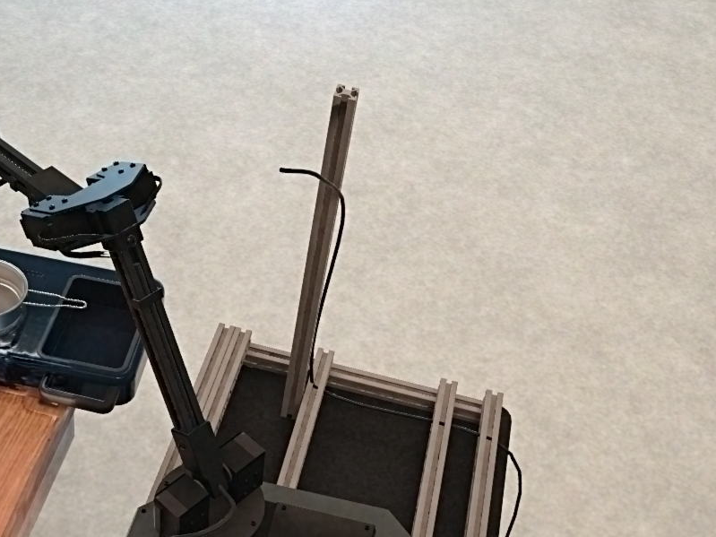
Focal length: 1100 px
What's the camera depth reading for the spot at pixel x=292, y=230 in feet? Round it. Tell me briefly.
8 feet or so.
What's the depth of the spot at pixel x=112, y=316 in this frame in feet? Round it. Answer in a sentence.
The depth is 4 feet.
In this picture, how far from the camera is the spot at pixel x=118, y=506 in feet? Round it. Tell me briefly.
Somewhere near 6 feet.
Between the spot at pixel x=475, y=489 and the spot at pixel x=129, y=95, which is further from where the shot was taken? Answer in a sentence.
The spot at pixel x=129, y=95 is the farther one.
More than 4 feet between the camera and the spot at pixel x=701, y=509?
yes
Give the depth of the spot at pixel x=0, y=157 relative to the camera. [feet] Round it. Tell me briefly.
Roughly 3 feet.
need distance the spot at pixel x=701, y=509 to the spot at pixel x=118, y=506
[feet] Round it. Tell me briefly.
Roughly 4 feet.
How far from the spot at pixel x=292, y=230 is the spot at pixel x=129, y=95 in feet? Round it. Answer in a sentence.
My estimate is 2 feet.
